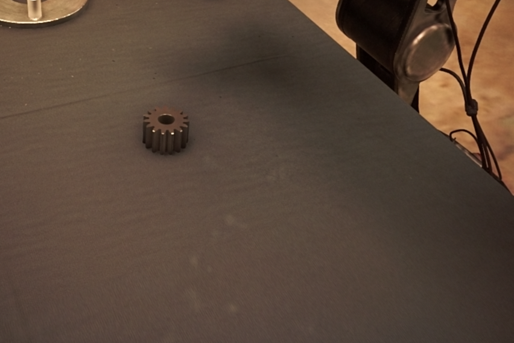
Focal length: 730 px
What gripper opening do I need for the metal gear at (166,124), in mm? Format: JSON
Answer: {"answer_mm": 42}
